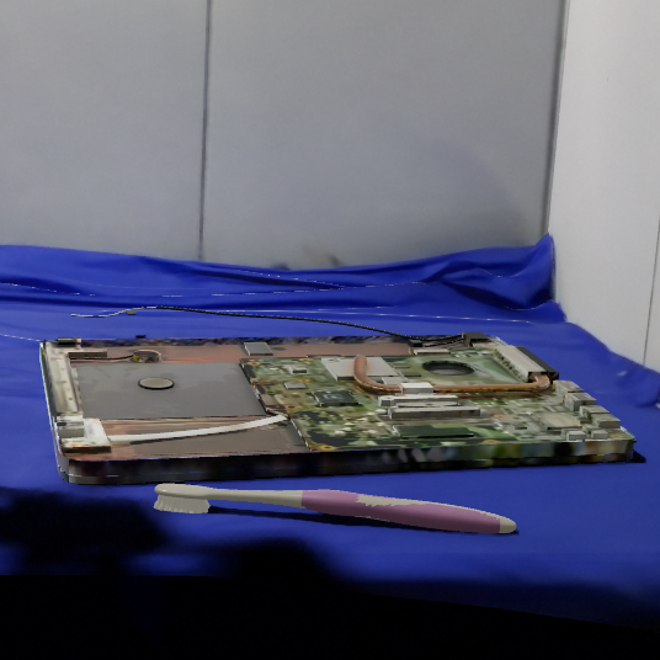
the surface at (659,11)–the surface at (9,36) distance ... 511 mm
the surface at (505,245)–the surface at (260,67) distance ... 262 mm
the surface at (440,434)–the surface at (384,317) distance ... 332 mm
